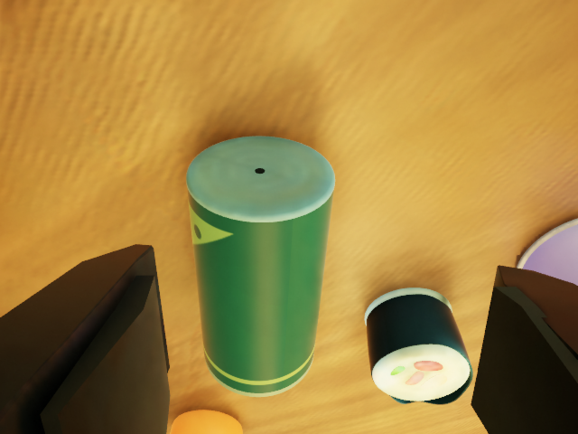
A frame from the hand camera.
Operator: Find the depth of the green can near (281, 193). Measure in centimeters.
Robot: It's roughly 12.4 cm from the lens.
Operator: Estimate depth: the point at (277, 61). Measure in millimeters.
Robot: Maybe 134 mm.
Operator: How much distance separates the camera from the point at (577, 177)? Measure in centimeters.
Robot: It's 15.6 cm away.
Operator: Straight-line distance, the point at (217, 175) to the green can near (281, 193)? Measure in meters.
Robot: About 0.018 m.
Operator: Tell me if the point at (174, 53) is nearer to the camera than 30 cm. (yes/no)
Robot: Yes
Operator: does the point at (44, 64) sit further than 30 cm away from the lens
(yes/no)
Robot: No
